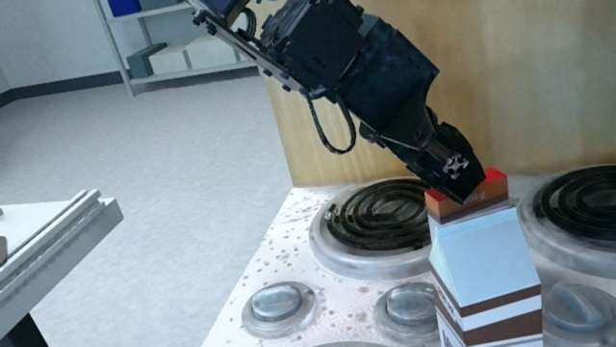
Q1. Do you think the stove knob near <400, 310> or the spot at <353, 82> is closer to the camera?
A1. spot at <353, 82>

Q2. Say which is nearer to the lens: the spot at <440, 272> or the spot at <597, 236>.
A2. spot at <440, 272>

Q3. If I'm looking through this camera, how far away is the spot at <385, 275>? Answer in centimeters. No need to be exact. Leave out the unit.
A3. 38

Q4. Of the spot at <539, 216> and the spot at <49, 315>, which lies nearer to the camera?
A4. spot at <539, 216>

